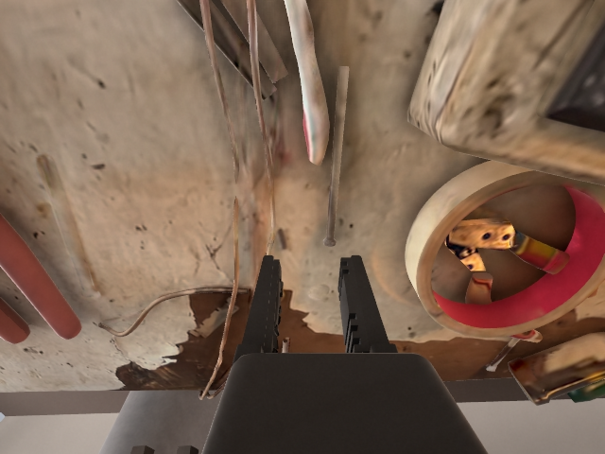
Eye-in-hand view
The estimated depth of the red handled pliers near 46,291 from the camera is 7 in.
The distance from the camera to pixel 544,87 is 3 in.
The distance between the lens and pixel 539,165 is 4 in.
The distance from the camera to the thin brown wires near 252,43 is 4 in.
